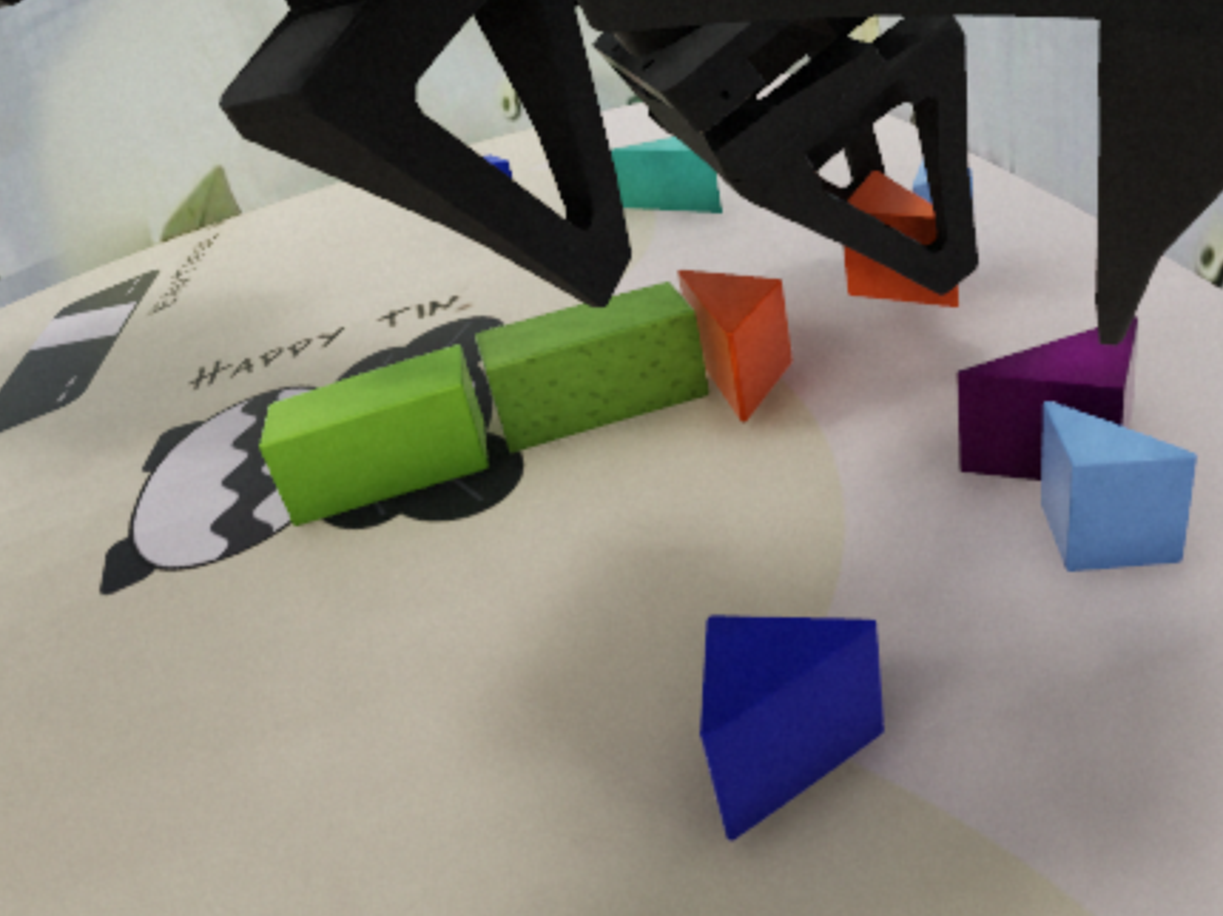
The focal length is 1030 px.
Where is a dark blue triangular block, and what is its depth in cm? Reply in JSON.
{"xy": [783, 692], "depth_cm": 16.2}
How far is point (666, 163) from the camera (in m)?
0.424
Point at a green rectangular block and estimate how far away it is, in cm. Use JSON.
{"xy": [558, 388], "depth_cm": 27.9}
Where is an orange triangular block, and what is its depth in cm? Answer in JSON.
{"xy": [755, 339], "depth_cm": 27.9}
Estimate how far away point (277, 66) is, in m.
0.119
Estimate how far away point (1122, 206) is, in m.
0.104
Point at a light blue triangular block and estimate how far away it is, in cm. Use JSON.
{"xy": [1110, 513], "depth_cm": 20.4}
